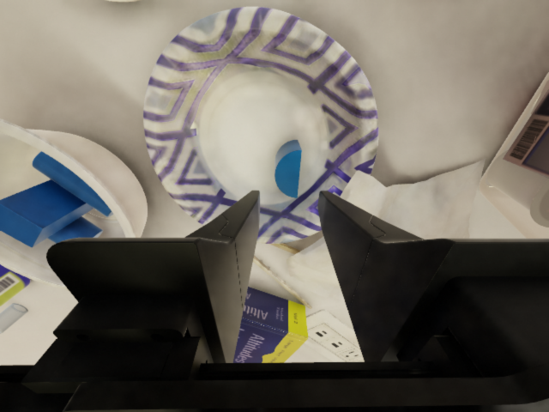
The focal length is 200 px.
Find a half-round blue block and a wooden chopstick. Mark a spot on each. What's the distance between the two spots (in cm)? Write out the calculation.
Half-round blue block: pixel (289, 176), depth ≈ 14.4 cm
Wooden chopstick: pixel (256, 260), depth ≈ 23.0 cm
Gap across the image ≈ 8.8 cm
Depth gap = 23.0 - 14.4 = 8.6 cm
Distance = √(gap across the image² + depth gap²) = √(8.8² + 8.6²) = 12.3 cm
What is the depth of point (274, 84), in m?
0.141
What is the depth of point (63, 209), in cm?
16.1
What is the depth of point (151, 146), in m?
0.135
